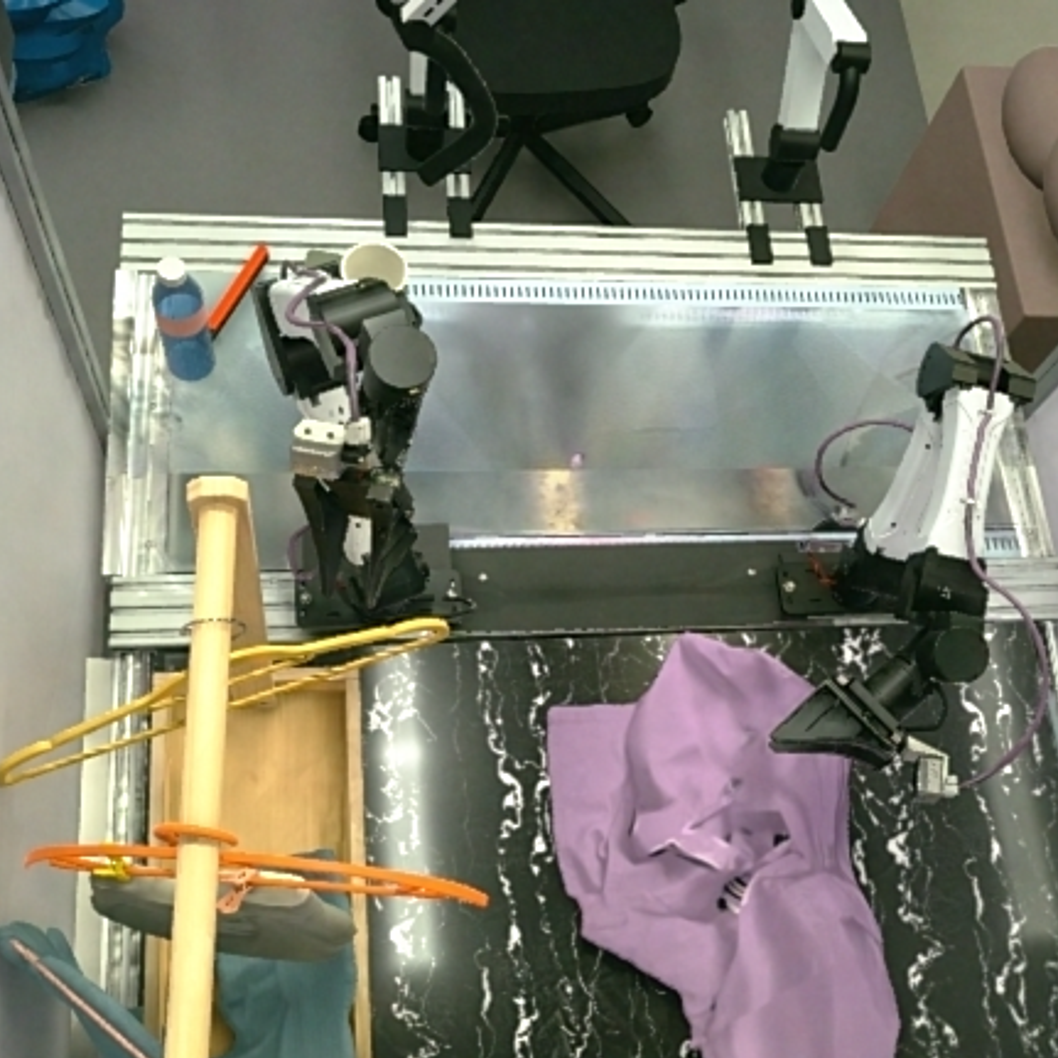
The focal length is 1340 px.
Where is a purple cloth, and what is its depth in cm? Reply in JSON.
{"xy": [654, 880], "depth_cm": 153.0}
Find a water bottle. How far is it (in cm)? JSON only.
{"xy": [187, 354], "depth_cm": 164.5}
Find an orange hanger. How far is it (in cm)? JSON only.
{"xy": [229, 860], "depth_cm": 102.9}
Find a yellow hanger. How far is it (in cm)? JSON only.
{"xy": [244, 656], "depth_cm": 110.3}
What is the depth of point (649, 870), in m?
1.534
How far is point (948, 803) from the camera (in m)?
1.671
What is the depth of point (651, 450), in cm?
178.7
